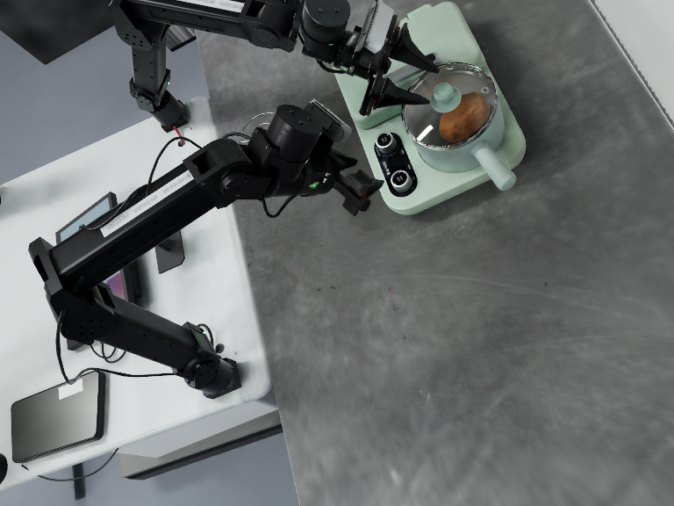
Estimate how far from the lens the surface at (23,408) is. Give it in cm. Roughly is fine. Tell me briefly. Depth: 128 cm.
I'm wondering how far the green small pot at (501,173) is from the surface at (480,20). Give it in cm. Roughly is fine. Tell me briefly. Straight line: 42 cm.
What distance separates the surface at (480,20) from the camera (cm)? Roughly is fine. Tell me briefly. About 125 cm.
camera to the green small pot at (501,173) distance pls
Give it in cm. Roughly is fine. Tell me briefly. Depth: 98 cm.
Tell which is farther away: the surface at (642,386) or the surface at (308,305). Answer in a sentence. The surface at (308,305) is the farther one.
